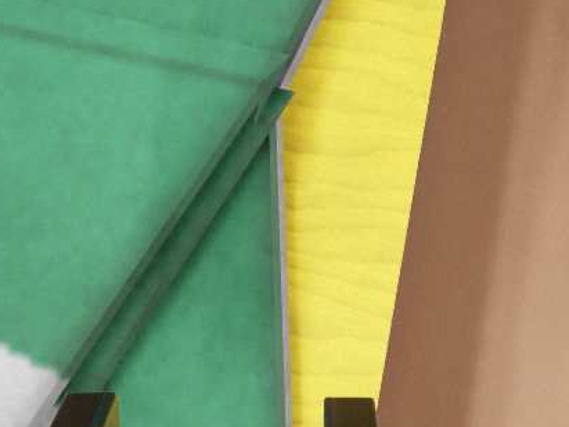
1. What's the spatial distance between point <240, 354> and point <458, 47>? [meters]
0.119 meters
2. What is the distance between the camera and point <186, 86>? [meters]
0.195 meters
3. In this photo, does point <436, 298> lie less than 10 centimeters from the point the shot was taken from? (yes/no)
no
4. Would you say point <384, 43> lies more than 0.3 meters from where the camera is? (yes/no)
no
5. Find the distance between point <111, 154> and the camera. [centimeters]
19.4 centimeters
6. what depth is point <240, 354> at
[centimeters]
19.8 centimeters
